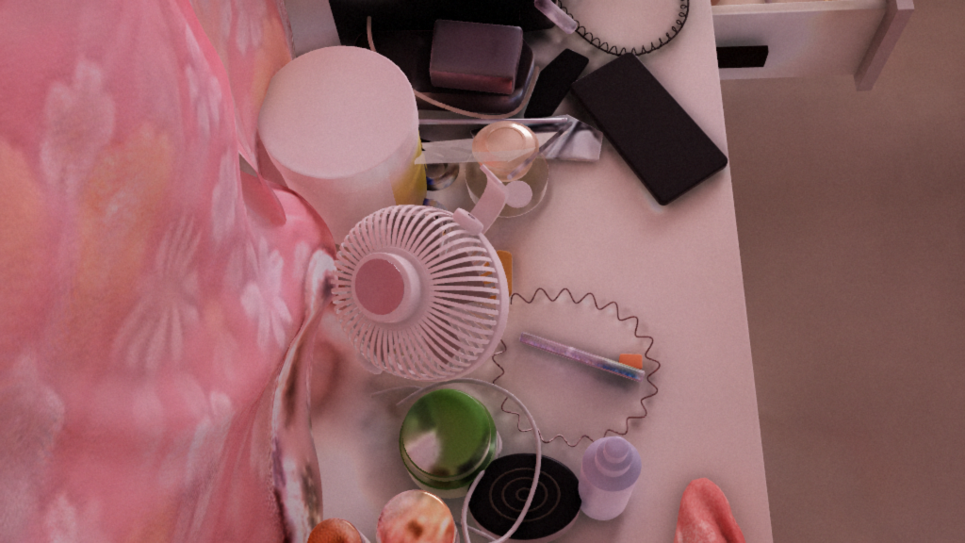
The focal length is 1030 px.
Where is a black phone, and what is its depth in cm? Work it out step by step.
Pixel: (678, 160)
Edges: (616, 151), (677, 102)
Apparent span = √((677 − 616)² + (151 − 102)²) = 78 px
True span ≈ 7.2 cm
Distance from the camera = focal length × true span / apparent span = 1030 × 7.2 / 78 = 95.1 cm
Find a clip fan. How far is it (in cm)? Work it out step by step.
Pixel: (417, 293)
Edges: (419, 205), (419, 380)
Apparent span = 380 − 205 = 175 px
True span ≈ 12.6 cm
Distance from the camera = focal length × true span / apparent span = 1030 × 12.6 / 175 = 74.2 cm
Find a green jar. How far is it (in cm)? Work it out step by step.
Pixel: (434, 429)
Edges: (414, 481), (478, 399)
Apparent span = √((478 − 414)² + (481 − 399)²) = 104 px
True span ≈ 7.6 cm
Distance from the camera = focal length × true span / apparent span = 1030 × 7.6 / 104 = 75.3 cm
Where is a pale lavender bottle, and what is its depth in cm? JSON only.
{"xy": [607, 474], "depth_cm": 64.8}
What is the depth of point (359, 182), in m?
0.756
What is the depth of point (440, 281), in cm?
67.9
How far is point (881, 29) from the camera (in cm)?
101.7
